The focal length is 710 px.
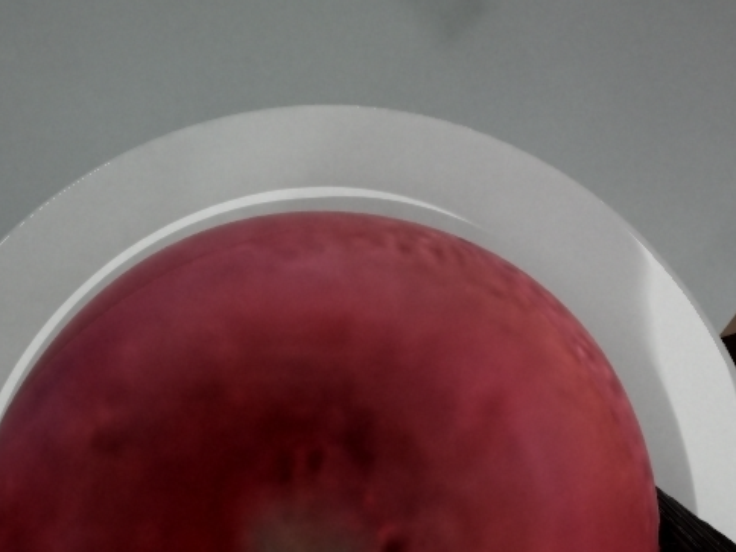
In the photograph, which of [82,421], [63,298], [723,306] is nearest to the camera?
[82,421]

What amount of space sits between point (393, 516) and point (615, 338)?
8.2cm

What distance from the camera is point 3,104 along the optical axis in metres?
0.364

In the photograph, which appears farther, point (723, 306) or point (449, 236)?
point (723, 306)

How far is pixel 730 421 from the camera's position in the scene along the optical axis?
12.5 cm

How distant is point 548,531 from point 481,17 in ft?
1.211

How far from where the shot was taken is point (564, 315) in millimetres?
72

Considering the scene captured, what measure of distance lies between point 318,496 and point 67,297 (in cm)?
8.3

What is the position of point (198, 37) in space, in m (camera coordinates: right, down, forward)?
(-0.090, -0.126, 0.378)

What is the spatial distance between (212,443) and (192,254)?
1.9 centimetres

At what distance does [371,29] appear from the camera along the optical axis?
38.3 cm

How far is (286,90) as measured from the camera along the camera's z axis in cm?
37.2

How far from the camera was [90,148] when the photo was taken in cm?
36.0

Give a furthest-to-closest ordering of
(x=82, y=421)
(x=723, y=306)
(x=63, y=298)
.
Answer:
1. (x=723, y=306)
2. (x=63, y=298)
3. (x=82, y=421)

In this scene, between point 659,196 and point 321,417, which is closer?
point 321,417

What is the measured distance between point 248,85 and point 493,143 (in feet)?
0.858

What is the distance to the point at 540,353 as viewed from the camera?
6.6cm

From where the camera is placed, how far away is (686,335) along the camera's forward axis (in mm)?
129

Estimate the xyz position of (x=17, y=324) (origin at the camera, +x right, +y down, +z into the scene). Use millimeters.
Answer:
(-62, 9, 126)

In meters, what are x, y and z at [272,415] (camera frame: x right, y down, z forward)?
(-0.008, 0.012, 0.063)

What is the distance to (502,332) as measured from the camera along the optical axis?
6.5 centimetres

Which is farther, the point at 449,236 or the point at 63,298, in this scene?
the point at 63,298
